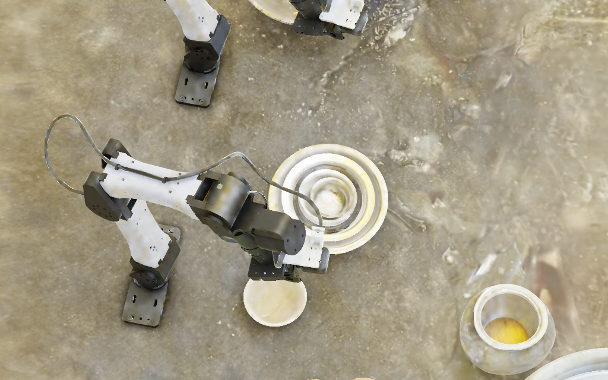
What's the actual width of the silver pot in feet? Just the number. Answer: 0.5
